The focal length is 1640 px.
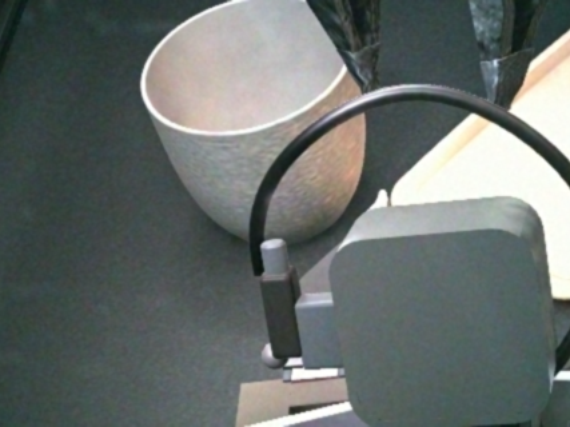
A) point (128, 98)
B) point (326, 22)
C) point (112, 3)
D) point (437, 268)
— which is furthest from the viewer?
point (112, 3)

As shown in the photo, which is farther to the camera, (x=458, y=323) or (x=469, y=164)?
(x=469, y=164)

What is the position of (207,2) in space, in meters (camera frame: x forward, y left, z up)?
(1.170, 0.055, 0.151)

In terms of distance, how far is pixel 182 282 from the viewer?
969 millimetres

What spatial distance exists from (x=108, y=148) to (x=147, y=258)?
0.373ft

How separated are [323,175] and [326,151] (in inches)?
0.64

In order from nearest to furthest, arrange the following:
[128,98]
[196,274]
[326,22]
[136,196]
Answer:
1. [326,22]
2. [196,274]
3. [136,196]
4. [128,98]

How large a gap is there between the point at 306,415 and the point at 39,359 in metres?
0.522

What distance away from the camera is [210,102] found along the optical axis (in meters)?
0.998

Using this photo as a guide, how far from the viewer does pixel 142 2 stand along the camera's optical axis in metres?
1.188

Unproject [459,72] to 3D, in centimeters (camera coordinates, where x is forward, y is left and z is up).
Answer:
(105.2, -11.2, 9.0)

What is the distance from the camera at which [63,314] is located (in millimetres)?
971

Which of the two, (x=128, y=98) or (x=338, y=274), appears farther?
(x=128, y=98)

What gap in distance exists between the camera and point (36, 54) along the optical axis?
1163 mm

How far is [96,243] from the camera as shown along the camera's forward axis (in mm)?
1010

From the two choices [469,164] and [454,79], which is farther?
[454,79]

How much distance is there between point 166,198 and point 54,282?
0.090 meters

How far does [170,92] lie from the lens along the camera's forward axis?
968 millimetres

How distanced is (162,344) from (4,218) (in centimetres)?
17.0

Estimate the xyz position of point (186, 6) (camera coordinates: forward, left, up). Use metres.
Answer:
(1.172, 0.071, 0.148)

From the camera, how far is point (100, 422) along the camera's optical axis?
90.3cm

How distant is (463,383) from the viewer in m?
0.376

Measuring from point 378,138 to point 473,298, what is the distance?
0.658 metres
